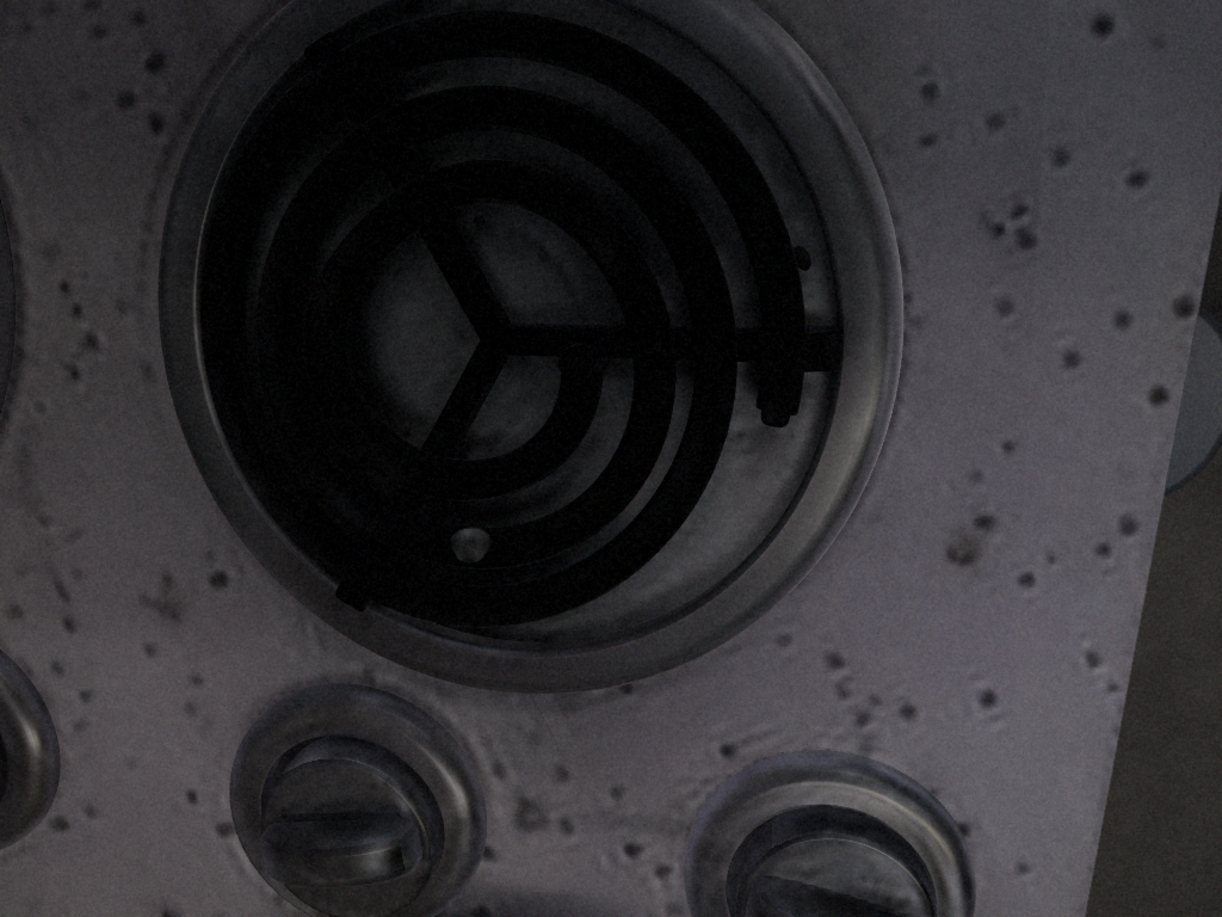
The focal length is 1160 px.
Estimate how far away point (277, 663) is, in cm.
23.6
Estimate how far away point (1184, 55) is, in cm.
18.0
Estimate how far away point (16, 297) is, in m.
0.227
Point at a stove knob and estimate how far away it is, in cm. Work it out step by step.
Location: (345, 818)
Edges: (275, 779), (428, 881)
Size in pixels = √((428 − 275)² + (881 − 779)²) = 184 px
Physical size ≈ 3.6 cm
Distance from the camera = focal length × physical size ÷ size in pixels = 1160 × 3.6 ÷ 184 = 22.7 cm
